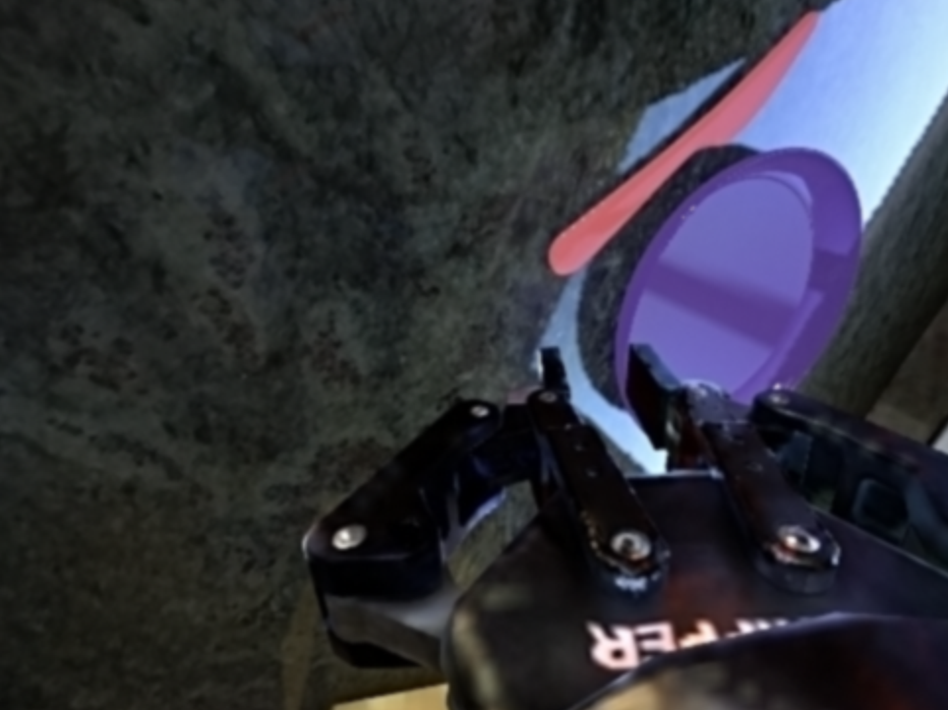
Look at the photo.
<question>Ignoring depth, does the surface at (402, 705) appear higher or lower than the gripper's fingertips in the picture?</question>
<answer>In the picture, the surface at (402, 705) appears lower than the gripper's fingertips.</answer>
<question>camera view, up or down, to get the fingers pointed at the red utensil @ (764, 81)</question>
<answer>The gripper, to aim squarely at the red utensil @ (764, 81), must move in the image up.</answer>
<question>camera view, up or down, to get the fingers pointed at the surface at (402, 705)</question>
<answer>The gripper, to aim squarely at the surface at (402, 705), must move in the image down.</answer>
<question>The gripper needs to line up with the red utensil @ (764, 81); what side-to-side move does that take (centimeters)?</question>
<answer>The lateral offset of the red utensil @ (764, 81) from the gripper fingertips is 9.5 centimeters right.</answer>
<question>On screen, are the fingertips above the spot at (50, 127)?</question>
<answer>No.</answer>
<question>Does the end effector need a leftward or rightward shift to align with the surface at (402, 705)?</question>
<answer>To grasp the surface at (402, 705), the jaws have to slide left.</answer>
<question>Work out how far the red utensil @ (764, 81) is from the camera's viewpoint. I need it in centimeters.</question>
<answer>The image puts the red utensil @ (764, 81) at a depth of 22.6 centimeters.</answer>
